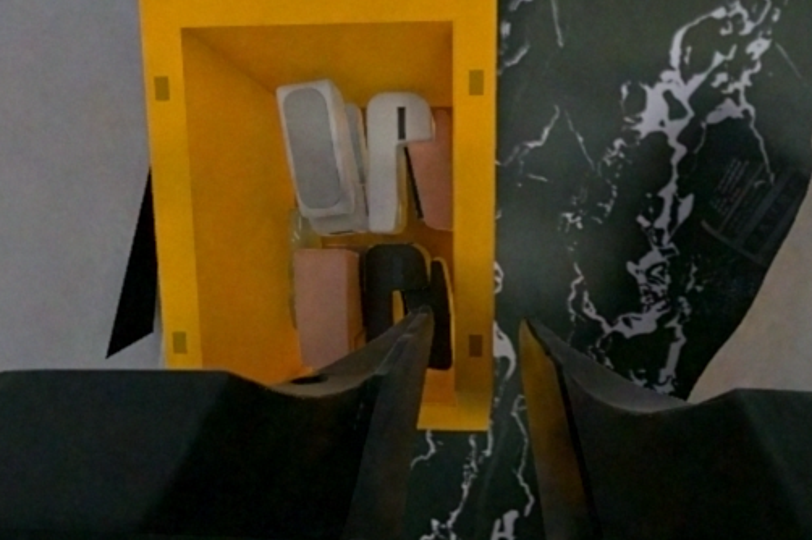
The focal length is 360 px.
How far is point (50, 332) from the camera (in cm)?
19.3
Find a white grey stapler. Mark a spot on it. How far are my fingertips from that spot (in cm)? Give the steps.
Where the fingertips would meet: pixel (477, 312), depth ≈ 13.8 cm
White grey stapler: pixel (334, 154), depth ≈ 15.4 cm
Forward = object depth - fingertip depth = 15.4 - 13.8 = 1.6 cm
Right of the fingertips ≈ -6.0 cm
Down from the fingertips ≈ -6.5 cm
Distance = √(forward² + right² + down²) = √(1.6² + (-6.0)² + (-6.5)²) = 9.0 cm
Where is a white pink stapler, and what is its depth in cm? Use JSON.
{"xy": [413, 128], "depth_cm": 17.0}
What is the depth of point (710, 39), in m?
0.187
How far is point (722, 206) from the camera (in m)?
0.194
